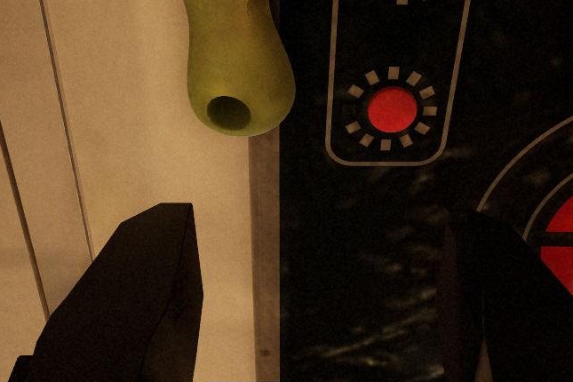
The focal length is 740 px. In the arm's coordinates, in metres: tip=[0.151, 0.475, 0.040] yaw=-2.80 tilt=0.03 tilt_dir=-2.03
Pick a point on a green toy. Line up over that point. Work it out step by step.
Green toy: pixel (236, 77)
Where the gripper would land: (312, 126)
Error right in the image ~ -0.015 m
Error up in the image ~ 0.023 m
Image right, in the arm's axes = (cos(yaw), sin(yaw)) = (cos(-2.80), sin(-2.80)) = (-0.942, -0.335)
Image up, in the arm's axes = (-sin(yaw), cos(yaw)) = (0.335, -0.942)
Move = error right * image right + error up * image up = -0.015 * (-0.942, -0.335) + 0.023 * (0.335, -0.942) = (0.022, -0.017) m
New position = tip + move = (0.151, 0.475) + (0.022, -0.017) = (0.173, 0.458) m
Distance to move = sqrt(0.022**2 + (-0.017)**2) = 0.028 m
Lined up already (within 0.02 m)? 0.028 >= 0.02, so no
